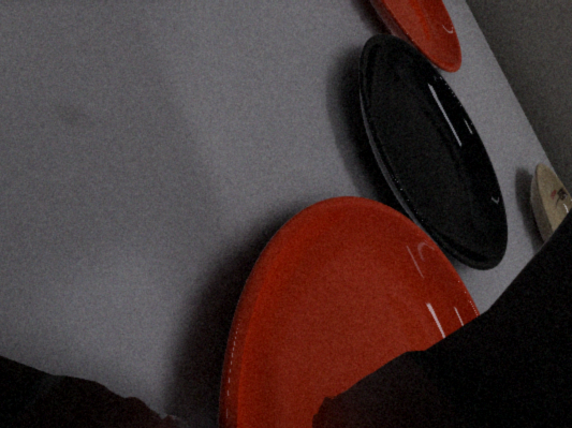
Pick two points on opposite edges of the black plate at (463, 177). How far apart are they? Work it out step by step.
Actual size ≈ 14.4 cm
Opposite edges: (372, 36), (489, 270)
Apparent size = √((489 - 372)² + (270 - 36)²) = 262 px
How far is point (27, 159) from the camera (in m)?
0.092
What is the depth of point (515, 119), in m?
0.462
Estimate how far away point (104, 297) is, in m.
0.093
